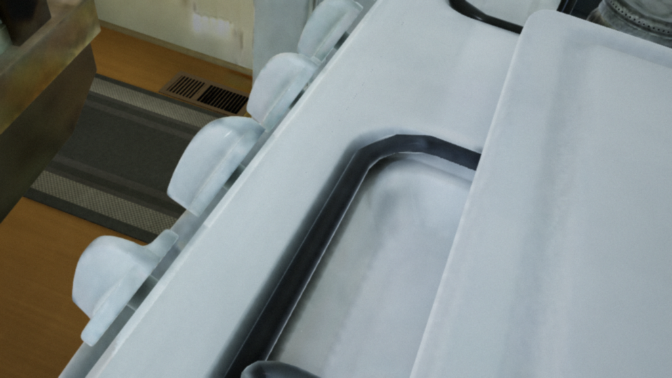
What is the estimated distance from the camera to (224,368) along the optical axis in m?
0.125

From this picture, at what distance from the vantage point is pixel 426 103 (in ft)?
0.669

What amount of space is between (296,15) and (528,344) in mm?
578

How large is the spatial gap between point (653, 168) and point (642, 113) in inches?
0.94

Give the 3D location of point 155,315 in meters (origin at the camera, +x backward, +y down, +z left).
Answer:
(-0.131, 0.033, 0.046)

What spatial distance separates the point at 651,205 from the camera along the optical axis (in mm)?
119

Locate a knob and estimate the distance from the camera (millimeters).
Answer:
[286,67], 271 millimeters

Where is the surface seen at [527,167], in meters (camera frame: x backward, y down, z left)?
(-0.121, -0.005, -0.046)

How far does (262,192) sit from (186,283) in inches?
1.52

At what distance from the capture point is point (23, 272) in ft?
3.742

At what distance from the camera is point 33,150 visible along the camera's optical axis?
35.4 cm

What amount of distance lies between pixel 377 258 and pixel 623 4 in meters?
0.253

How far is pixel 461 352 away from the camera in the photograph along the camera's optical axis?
0.285 feet

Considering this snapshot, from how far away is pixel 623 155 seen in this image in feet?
0.425

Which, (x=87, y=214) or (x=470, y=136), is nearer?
(x=470, y=136)

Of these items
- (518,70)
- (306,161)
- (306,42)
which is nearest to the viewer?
(518,70)

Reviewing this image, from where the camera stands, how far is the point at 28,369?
1002mm

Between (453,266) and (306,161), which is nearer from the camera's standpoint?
(453,266)
